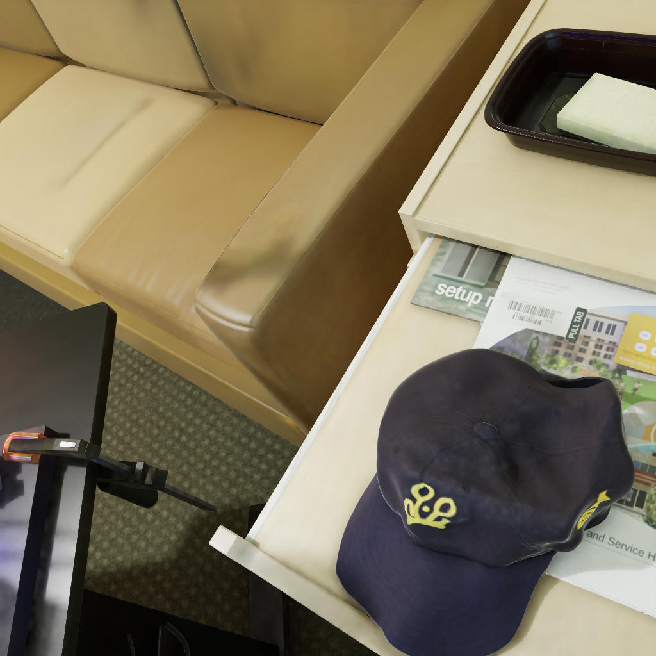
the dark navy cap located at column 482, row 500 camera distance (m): 0.464
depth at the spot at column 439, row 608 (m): 0.484
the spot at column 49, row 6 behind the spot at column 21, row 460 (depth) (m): 0.944
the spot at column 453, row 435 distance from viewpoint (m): 0.491
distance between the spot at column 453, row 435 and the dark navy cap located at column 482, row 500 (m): 0.051
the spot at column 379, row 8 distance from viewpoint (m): 0.995
